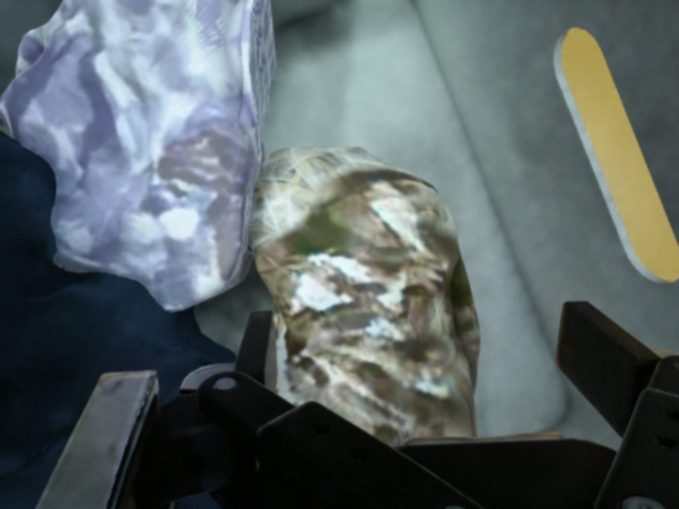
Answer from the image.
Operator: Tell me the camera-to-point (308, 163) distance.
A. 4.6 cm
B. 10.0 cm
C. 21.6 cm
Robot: C. 21.6 cm
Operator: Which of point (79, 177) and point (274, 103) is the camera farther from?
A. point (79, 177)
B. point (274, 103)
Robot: B. point (274, 103)
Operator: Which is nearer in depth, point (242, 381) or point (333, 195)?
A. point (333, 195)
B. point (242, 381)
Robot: B. point (242, 381)
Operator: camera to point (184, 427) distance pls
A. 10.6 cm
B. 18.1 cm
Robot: A. 10.6 cm
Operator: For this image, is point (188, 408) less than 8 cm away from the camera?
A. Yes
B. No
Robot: B. No
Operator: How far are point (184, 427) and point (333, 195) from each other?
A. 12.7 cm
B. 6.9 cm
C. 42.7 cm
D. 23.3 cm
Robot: A. 12.7 cm
